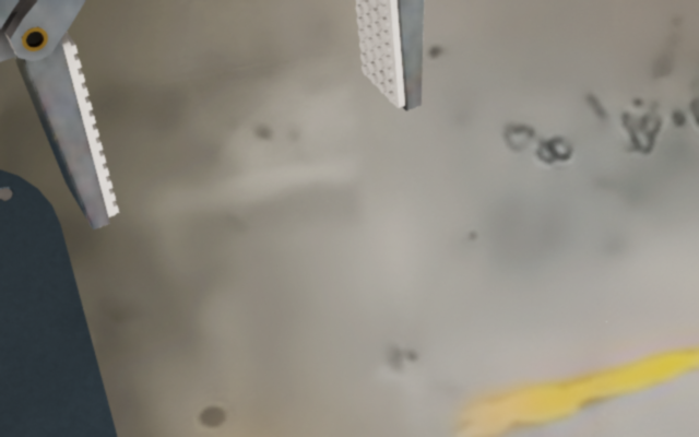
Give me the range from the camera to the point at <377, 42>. Approximately 37.9cm.
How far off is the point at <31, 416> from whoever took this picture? Looks like 101.1cm.
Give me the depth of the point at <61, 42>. Roughly 32.4cm from the viewpoint.
